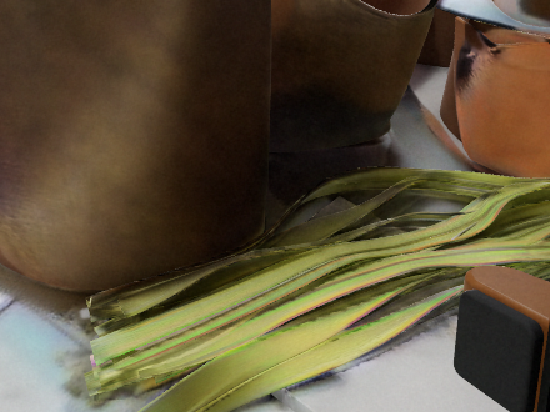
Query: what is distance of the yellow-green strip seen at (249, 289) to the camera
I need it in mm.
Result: Its depth is about 561 millimeters.
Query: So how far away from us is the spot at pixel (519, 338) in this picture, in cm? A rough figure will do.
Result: Estimated at 14 centimeters.
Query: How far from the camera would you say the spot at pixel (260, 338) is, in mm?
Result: Somewhere near 541 millimeters.
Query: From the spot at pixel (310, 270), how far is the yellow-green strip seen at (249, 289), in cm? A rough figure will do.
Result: approx 6 centimeters
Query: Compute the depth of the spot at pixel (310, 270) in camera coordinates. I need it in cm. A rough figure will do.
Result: Around 59 centimeters.
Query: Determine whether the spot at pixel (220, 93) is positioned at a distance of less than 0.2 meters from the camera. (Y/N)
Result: N.
